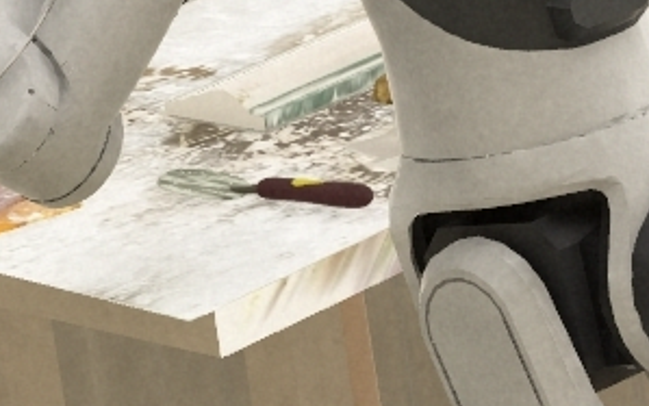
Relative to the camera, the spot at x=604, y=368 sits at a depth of 13.3 ft.
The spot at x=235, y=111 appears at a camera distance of 14.9 ft.
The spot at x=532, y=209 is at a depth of 13.5 ft.
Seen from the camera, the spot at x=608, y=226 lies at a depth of 13.3 ft.
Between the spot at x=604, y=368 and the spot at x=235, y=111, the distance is 1.9 ft.
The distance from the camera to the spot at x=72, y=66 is 12.7 ft.
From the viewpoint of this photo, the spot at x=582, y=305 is 13.3 ft away.
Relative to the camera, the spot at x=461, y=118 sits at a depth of 13.3 ft.
